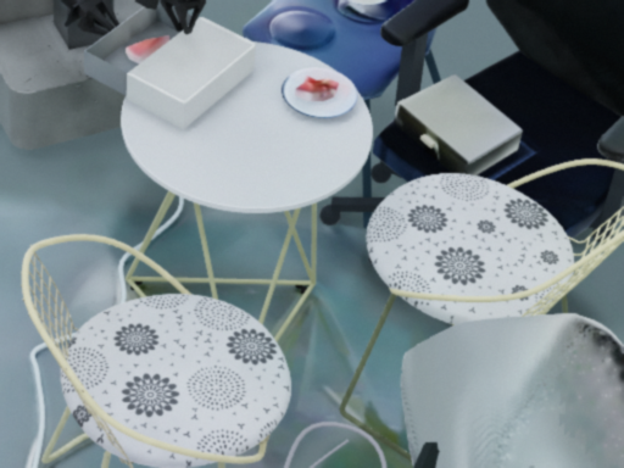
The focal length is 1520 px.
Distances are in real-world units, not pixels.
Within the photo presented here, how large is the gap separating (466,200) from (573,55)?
1.703ft

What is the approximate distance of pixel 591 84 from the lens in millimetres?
3582

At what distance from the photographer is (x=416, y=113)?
135.58 inches

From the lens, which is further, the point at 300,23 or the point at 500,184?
the point at 300,23

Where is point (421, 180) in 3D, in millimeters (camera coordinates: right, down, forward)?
(236, -115, 3297)

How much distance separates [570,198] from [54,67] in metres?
1.318

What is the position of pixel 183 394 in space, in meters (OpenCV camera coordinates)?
(-0.236, 0.294, 2.797)

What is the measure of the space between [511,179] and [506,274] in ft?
1.207

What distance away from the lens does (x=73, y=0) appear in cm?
320.1

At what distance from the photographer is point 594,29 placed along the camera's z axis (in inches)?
135.30

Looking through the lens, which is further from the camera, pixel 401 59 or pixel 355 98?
pixel 401 59

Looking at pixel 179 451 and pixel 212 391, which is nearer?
pixel 179 451

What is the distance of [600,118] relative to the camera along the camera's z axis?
3.596 m

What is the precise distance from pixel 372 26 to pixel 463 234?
2.742 feet

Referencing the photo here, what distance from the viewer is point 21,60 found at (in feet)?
12.420

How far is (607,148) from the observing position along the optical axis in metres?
3.190

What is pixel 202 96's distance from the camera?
3.081 meters
